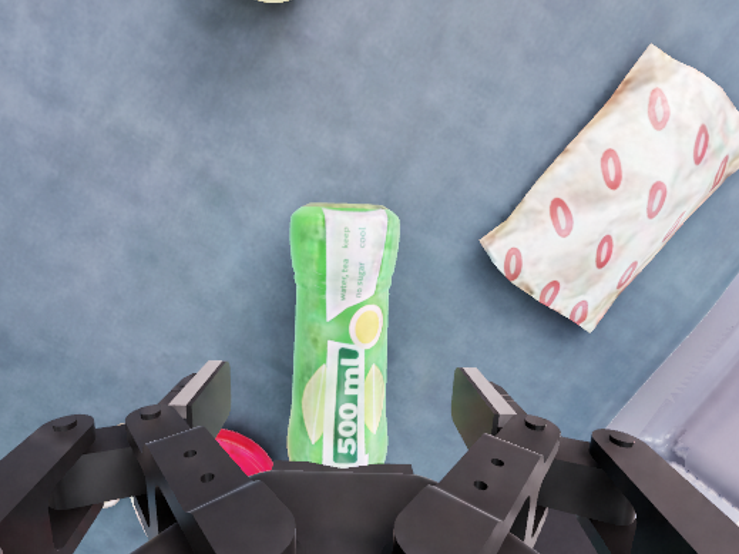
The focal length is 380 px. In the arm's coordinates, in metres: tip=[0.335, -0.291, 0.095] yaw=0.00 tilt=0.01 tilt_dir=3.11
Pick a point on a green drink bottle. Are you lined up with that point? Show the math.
Green drink bottle: at (332, 366)
Going straight down, the gripper lands at: (342, 337)
Gap right in the picture ≈ -0.005 m
Gap up in the picture ≈ -0.017 m
Picture right, in the arm's axes = (cos(yaw), sin(yaw)) = (cos(0.00), sin(0.00)) = (1.000, 0.000)
Picture up, in the arm's axes = (-sin(yaw), cos(yaw)) = (0.000, 1.000)
Move = gap right * picture right + gap up * picture up = -0.005 * (1.000, 0.000) + (-0.017) * (0.000, 1.000) = (-0.005, -0.017) m
Goal = tip + move = (0.335, -0.291) + (-0.005, -0.017) = (0.330, -0.308) m
Length of the move = sqrt((-0.005)^2 + (-0.017)^2) = 0.018 m
Lined up (within 0.02 m)? 0.018 < 0.02, so yes
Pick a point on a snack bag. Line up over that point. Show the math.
Snack bag: at (575, 211)
Going straight down, the gripper lands at: (342, 337)
Gap right in the picture ≈ 0.138 m
Gap up in the picture ≈ 0.071 m
Picture right, in the arm's axes = (cos(yaw), sin(yaw)) = (cos(0.00), sin(0.00)) = (1.000, 0.000)
Picture up, in the arm's axes = (-sin(yaw), cos(yaw)) = (0.000, 1.000)
Move = gap right * picture right + gap up * picture up = 0.138 * (1.000, 0.000) + 0.071 * (0.000, 1.000) = (0.138, 0.071) m
Goal = tip + move = (0.335, -0.291) + (0.138, 0.071) = (0.473, -0.220) m
Length of the move = sqrt(0.138^2 + 0.071^2) = 0.155 m
Lined up to begin with (within 0.02 m)? 0.155 >= 0.02, so no
